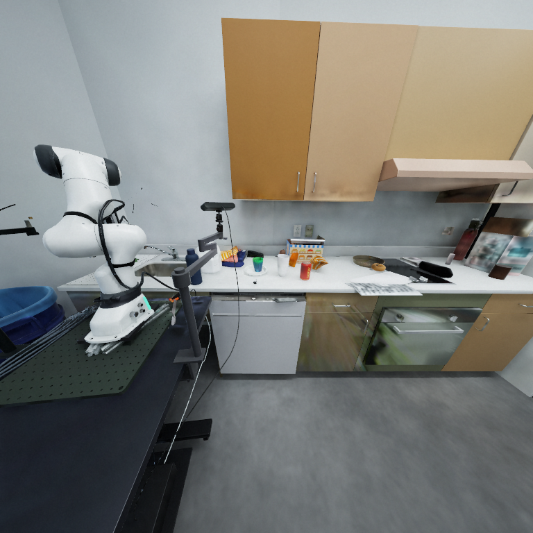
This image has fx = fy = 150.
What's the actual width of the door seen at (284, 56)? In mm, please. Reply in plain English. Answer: Close to 456 millimetres.
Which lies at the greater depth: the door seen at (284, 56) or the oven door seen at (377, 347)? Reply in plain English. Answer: Farther: the oven door
